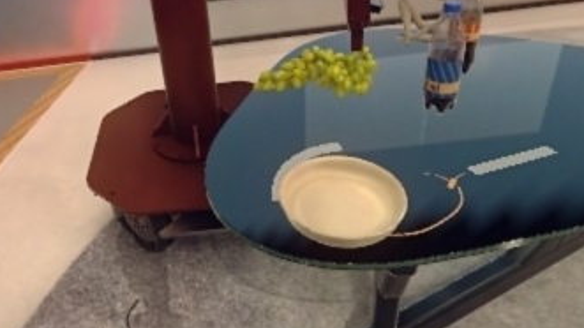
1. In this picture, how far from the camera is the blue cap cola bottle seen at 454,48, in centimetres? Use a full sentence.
The picture puts the blue cap cola bottle seen at 454,48 at a depth of 98.2 cm.
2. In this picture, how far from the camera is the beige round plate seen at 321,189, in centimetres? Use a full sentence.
The picture puts the beige round plate seen at 321,189 at a depth of 88.2 cm.
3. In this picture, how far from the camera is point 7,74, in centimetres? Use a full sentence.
The picture puts point 7,74 at a depth of 210.7 cm.
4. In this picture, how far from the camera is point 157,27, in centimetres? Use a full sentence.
The picture puts point 157,27 at a depth of 103.8 cm.
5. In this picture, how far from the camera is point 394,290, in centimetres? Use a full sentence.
The picture puts point 394,290 at a depth of 89.2 cm.
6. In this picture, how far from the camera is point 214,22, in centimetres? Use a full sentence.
The picture puts point 214,22 at a depth of 222.8 cm.
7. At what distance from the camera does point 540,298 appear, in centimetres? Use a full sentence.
Measured from the camera, point 540,298 is 120.9 cm away.
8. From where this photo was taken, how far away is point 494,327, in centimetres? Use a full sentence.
Point 494,327 lies at roughly 114.9 cm from the camera.
